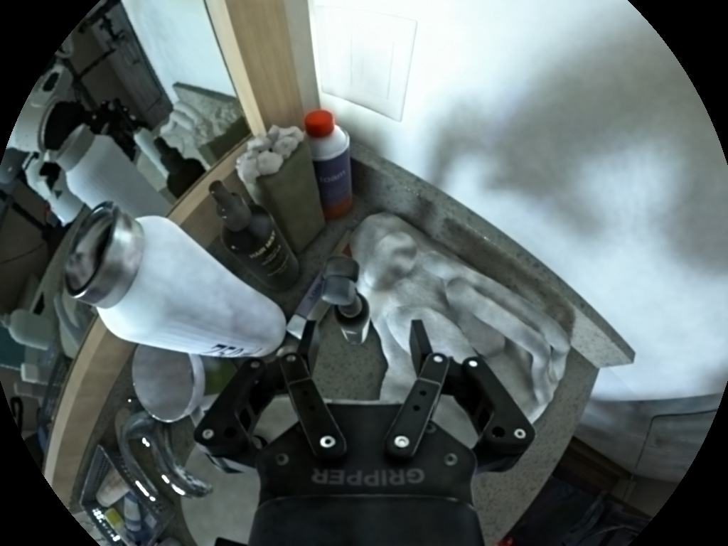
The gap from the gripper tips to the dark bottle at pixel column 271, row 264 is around 0.130 m.
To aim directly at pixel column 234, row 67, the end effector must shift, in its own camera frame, up.
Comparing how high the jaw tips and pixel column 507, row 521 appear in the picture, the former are higher.
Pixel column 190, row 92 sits 0.237 m from the gripper's fingertips.
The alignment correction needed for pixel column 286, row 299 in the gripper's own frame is 0.099 m to the left and 0.050 m down.
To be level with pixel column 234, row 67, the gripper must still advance 0.059 m.
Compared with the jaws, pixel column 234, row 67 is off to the left.
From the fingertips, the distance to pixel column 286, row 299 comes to 0.174 m.
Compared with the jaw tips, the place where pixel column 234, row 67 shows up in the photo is higher.
